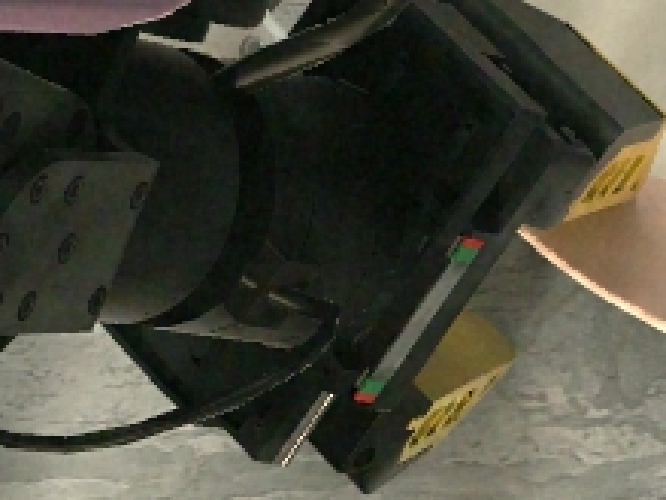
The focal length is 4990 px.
depth reading for pixel 249,480:
112 cm
camera-to-pixel 37,440 distance:
98 cm
lens-to-pixel 549,368 distance:
113 cm
